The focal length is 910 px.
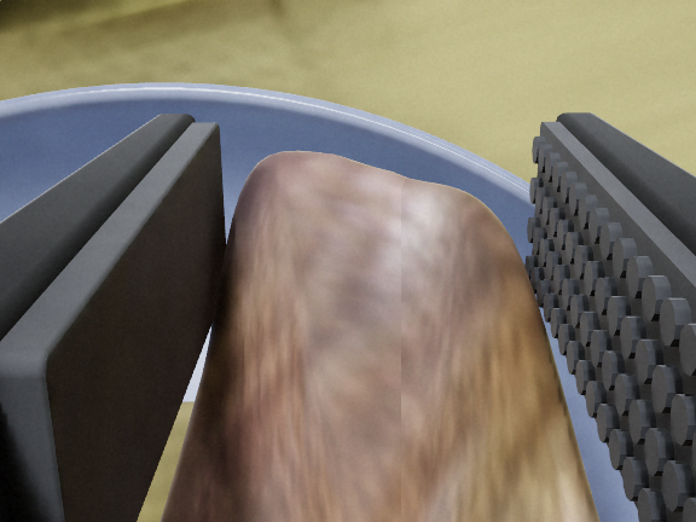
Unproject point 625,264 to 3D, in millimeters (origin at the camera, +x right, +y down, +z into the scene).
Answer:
(21, 0, 69)

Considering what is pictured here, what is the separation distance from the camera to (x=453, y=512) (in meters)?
0.087

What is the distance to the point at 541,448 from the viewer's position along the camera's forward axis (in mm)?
93

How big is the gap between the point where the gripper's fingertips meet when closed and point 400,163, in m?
0.046

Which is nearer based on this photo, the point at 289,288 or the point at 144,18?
the point at 289,288

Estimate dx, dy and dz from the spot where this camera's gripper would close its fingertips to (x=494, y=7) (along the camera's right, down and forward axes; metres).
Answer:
(0.029, -0.048, 0.088)

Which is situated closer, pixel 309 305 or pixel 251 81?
pixel 309 305

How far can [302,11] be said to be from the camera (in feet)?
0.648

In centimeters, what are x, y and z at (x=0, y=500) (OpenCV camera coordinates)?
(-1.9, 1.3, 5.0)

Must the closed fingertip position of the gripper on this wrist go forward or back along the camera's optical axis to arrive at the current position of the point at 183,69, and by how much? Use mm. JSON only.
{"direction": "forward", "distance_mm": 83}

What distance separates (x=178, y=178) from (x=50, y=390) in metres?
0.037

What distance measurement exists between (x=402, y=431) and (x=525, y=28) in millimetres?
129

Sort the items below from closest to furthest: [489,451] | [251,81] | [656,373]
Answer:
[656,373], [489,451], [251,81]

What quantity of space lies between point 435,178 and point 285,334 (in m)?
0.066

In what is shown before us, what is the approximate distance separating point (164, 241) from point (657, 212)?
0.131ft

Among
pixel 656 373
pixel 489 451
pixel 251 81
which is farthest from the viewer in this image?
pixel 251 81

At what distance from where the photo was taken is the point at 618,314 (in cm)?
7.0

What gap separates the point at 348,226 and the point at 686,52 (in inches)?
4.92

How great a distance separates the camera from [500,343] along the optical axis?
9.6 cm

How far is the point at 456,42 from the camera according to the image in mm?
195

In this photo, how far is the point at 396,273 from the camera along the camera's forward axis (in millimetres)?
98

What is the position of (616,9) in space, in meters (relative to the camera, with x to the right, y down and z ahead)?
(0.058, -0.055, 0.198)

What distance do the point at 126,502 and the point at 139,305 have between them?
1.4 cm

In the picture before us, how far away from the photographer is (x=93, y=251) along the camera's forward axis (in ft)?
0.209

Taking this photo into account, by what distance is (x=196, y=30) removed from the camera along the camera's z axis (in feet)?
0.642

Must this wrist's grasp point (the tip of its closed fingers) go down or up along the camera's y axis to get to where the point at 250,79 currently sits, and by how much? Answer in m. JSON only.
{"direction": "up", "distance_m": 0.031}

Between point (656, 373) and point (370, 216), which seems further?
point (370, 216)
